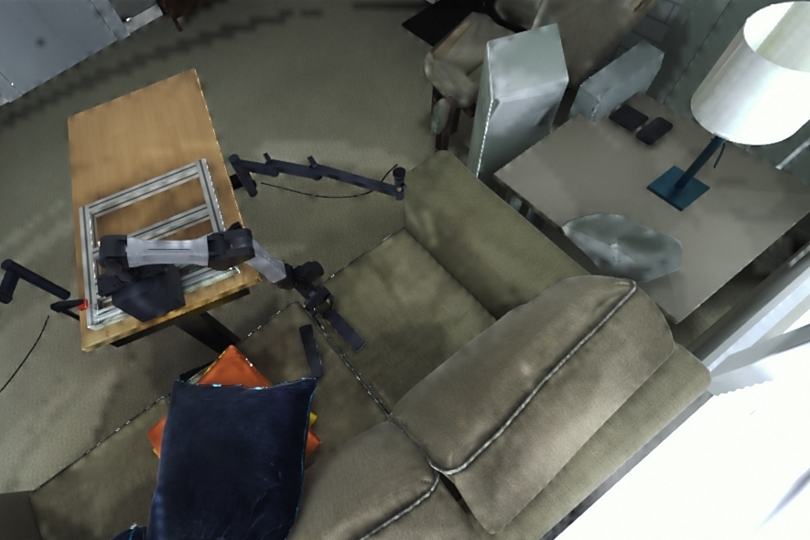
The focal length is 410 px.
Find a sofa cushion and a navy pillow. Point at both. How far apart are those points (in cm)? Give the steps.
Sofa cushion: pixel (550, 341), depth: about 92.8 cm
Navy pillow: pixel (240, 441), depth: about 99.9 cm
Offset in the image plane: about 77.1 cm
Depth offset = 99.9 - 92.8 = 7.1 cm
Total distance = sqrt(offset in the image plane^2 + depth offset^2) = sqrt(77.1^2 + 7.1^2) = 77.4 cm
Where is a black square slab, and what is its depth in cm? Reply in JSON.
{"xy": [631, 117], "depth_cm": 137.2}
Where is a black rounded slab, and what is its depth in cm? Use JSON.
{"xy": [656, 132], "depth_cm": 131.3}
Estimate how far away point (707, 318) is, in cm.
172.9
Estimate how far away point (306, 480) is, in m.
1.102
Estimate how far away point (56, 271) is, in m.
2.388
